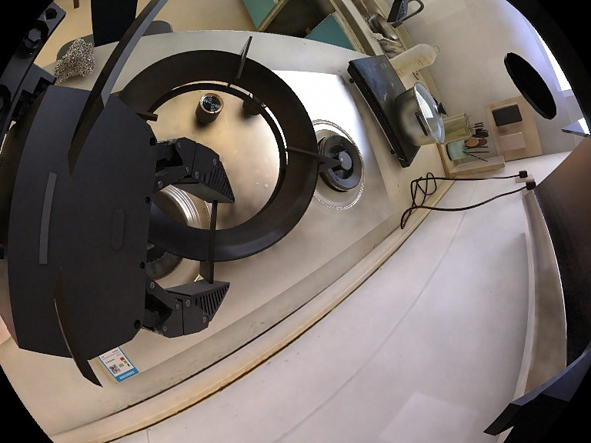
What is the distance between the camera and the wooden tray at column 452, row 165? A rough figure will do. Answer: 43 inches
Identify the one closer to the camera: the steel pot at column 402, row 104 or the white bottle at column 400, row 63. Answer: the steel pot
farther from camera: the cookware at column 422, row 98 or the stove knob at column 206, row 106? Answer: the cookware
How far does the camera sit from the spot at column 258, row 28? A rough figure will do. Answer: 46 inches
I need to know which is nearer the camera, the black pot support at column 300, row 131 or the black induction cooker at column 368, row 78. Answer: the black pot support
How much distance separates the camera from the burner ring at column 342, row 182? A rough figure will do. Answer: 18 inches
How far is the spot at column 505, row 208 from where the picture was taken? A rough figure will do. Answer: 18 inches
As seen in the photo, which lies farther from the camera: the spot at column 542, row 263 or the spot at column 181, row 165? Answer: the spot at column 542, row 263
